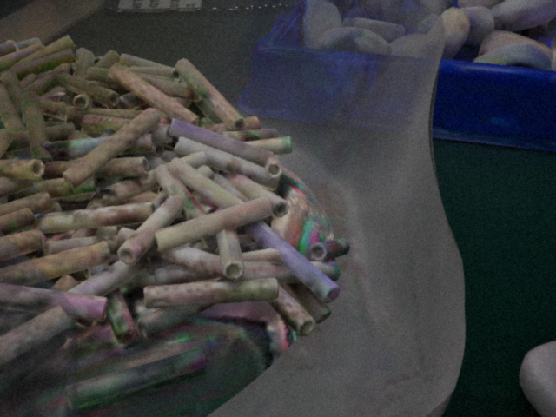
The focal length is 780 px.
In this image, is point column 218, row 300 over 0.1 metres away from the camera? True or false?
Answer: true
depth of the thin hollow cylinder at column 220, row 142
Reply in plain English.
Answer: Around 0.234 metres.
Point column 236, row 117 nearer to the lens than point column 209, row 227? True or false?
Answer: false
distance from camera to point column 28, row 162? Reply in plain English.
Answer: It's roughly 0.208 metres from the lens.
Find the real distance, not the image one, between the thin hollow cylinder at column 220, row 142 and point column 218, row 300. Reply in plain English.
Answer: roughly 0.060 metres
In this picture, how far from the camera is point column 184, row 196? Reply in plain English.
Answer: Point column 184, row 196 sits about 0.215 metres away.
